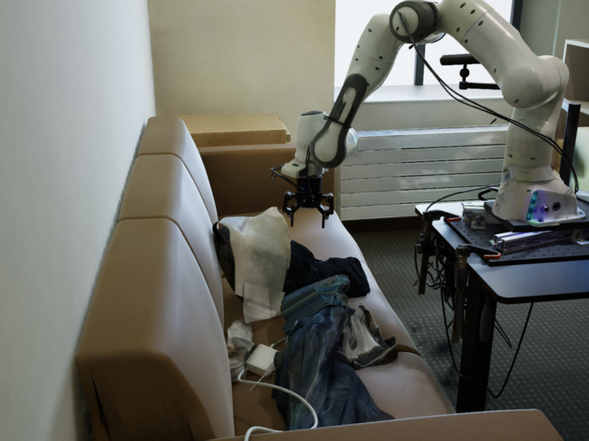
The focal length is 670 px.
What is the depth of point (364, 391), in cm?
152.3
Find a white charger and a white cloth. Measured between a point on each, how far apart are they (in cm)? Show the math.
White charger: at (260, 366), depth: about 170.0 cm
White cloth: at (266, 281), depth: about 189.9 cm
Gap across the image: about 19.7 cm
Depth gap = 189.9 - 170.0 = 19.9 cm
Straight-line distance = sqrt(gap across the image^2 + depth gap^2) = sqrt(19.7^2 + 19.9^2) = 28.0 cm
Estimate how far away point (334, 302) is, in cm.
172.7
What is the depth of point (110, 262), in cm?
130.7
